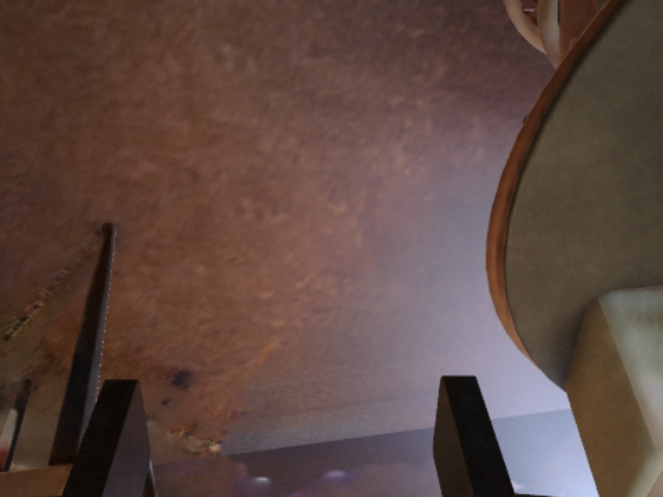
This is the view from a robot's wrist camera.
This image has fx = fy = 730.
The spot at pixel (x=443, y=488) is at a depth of 5.6 in.
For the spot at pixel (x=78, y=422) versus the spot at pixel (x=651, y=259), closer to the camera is the spot at pixel (x=651, y=259).
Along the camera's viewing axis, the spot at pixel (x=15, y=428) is 51.6 in out.
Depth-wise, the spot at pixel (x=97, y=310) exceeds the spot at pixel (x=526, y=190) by 24.3 in.
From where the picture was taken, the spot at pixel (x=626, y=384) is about 15.5 in away.
